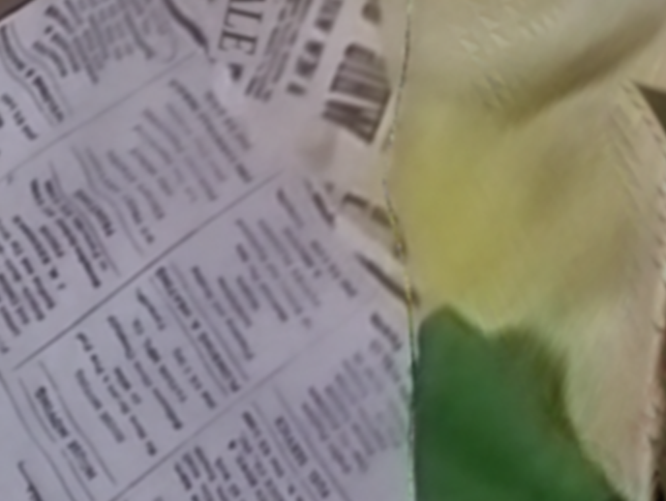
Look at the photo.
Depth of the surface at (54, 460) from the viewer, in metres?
Close to 0.394 metres.
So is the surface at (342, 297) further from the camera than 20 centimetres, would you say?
Yes
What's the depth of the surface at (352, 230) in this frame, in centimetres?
41.5 centimetres.
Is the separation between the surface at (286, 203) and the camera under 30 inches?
Yes
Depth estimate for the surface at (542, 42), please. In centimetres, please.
Close to 47.9 centimetres.
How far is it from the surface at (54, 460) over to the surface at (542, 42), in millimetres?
Best guess: 218 millimetres.
